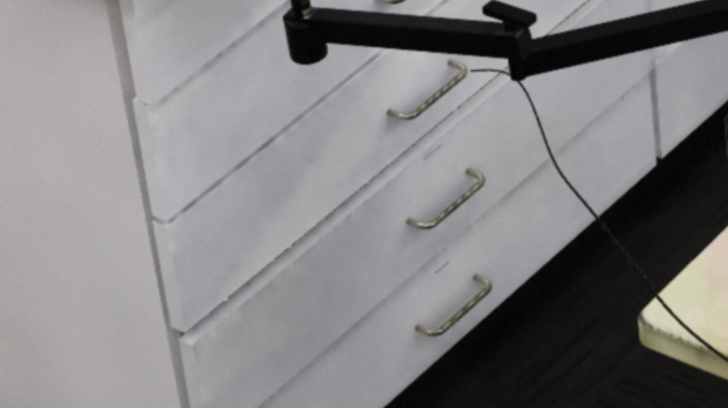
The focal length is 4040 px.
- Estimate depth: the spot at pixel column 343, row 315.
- 416 cm
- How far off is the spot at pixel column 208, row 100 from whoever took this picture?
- 387 cm
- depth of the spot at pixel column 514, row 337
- 454 cm
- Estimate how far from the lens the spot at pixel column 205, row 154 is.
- 390 cm
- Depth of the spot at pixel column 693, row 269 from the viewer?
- 335 cm
